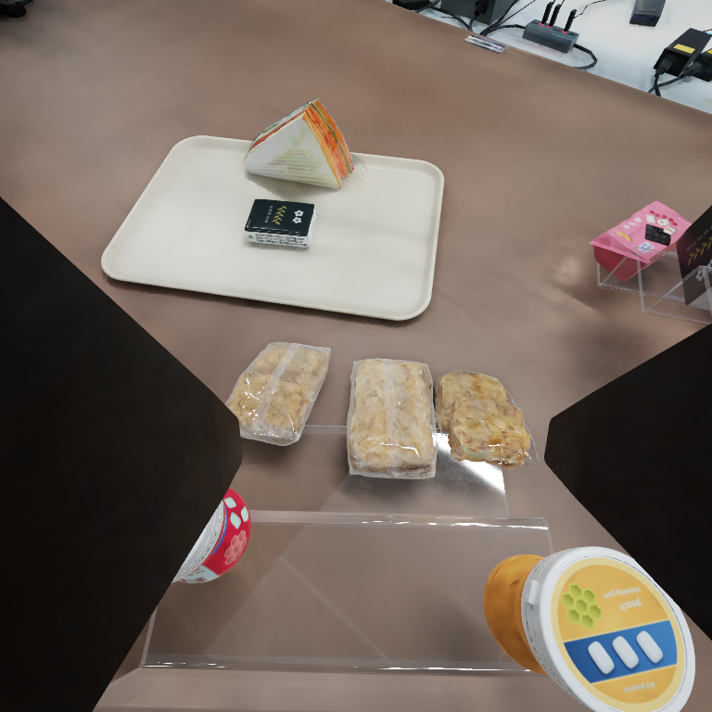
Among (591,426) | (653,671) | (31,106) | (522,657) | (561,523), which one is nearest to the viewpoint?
(591,426)

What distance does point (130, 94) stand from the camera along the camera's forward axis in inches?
24.86

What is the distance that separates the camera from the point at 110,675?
0.156 ft

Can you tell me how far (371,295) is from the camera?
1.412 feet

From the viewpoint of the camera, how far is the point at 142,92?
0.634 metres

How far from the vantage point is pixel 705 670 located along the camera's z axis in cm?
27.4

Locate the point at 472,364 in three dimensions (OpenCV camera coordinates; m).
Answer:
(0.118, 0.009, 0.392)

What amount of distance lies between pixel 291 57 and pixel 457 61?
0.969 feet

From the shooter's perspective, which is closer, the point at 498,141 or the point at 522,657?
the point at 522,657

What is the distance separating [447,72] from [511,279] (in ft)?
1.499

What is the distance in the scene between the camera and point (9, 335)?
1.33 inches

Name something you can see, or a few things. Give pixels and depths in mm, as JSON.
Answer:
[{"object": "wrapped snack", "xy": [387, 398], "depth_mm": 328}, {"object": "clear display rack", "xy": [655, 295], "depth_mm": 320}, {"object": "orange container", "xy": [496, 602], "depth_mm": 197}, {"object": "white tray", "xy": [184, 211], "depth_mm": 494}, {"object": "wrapped sandwich", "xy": [291, 143], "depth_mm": 459}]

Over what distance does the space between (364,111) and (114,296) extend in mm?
461

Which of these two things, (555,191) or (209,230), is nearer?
(209,230)

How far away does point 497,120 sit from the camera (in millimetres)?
597

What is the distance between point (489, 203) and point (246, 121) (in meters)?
0.390

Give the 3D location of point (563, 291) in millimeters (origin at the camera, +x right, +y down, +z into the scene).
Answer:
(235, -73, 437)

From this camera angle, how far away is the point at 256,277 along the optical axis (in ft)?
1.451
